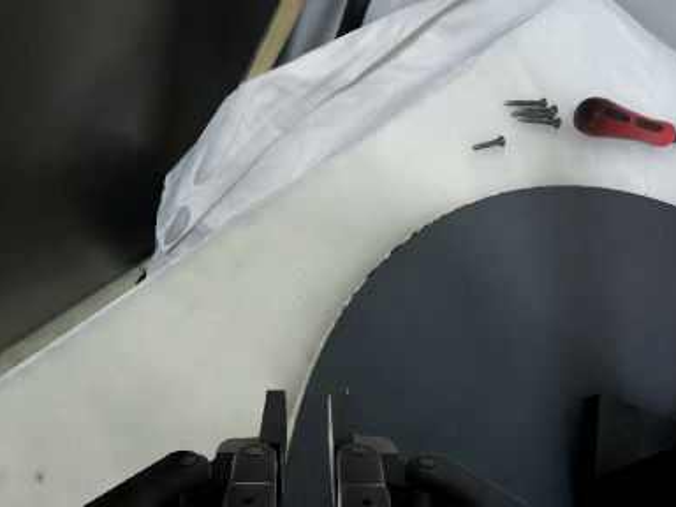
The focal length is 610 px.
From where this photo was taken, how far away is the spot at pixel (x=421, y=331)? (in mm) Number only.
=> 330
Would you say the wooden stick at (x=257, y=66) is behind the red screwdriver at (x=588, y=120), depth-wise, from the camera's view?
=> Yes
what depth is the spot at pixel (x=34, y=127) at
(in mm) Number only.
=> 623
